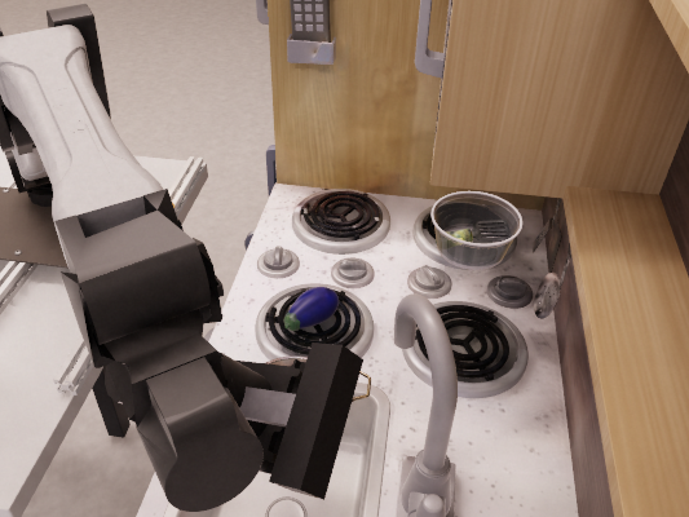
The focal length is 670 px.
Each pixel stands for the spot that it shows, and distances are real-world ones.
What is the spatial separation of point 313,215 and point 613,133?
486 mm

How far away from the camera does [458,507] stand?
1.964 feet

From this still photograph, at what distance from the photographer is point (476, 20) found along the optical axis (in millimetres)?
428

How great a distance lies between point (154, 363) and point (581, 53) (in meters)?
0.33

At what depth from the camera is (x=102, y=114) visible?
427mm

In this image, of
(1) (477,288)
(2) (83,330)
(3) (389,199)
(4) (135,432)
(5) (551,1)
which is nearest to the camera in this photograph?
(2) (83,330)

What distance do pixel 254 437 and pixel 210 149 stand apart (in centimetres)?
193.5

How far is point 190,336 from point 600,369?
228 mm

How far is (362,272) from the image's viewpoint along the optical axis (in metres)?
0.82

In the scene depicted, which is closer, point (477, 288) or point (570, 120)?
point (570, 120)

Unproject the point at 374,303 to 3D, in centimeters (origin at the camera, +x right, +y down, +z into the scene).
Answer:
(3.5, 5.3, 79.4)

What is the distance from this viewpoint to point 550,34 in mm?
427

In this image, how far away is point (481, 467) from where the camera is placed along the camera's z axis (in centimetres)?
63.0

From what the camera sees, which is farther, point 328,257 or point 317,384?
point 328,257

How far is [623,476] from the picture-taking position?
31.3 centimetres

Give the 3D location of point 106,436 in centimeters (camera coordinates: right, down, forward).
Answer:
(-48.7, 36.4, 134.5)

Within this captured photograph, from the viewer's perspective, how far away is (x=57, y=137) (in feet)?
1.34
